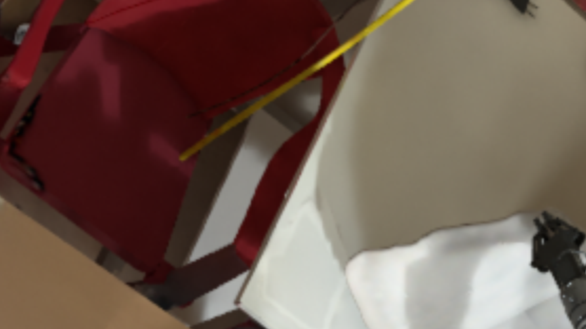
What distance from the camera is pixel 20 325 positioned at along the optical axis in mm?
4211

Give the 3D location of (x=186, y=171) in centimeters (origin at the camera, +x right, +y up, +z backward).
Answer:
(-18.7, -1.3, -505.4)

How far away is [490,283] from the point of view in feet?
14.423

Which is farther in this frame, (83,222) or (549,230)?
(83,222)

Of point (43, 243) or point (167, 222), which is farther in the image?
point (167, 222)

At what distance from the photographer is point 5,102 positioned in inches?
187.70

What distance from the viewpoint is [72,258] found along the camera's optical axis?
14.108 ft

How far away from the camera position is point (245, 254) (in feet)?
16.115

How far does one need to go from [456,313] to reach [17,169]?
83.6cm

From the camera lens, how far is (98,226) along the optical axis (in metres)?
4.909

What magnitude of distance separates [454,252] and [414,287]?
0.116 meters

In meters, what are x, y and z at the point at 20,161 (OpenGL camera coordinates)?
(-0.461, 0.005, -4.855)

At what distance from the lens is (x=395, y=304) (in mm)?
4493

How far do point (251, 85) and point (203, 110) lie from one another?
11.2 cm

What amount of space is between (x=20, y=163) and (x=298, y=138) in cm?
48.7

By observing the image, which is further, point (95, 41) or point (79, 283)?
point (95, 41)

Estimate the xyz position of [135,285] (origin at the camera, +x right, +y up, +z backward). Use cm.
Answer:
(-27.3, -21.0, -499.7)

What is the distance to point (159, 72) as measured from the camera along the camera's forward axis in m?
5.082

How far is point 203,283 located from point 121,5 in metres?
0.504

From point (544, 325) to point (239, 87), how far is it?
0.851 m

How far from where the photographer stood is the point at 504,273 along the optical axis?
436.9 cm
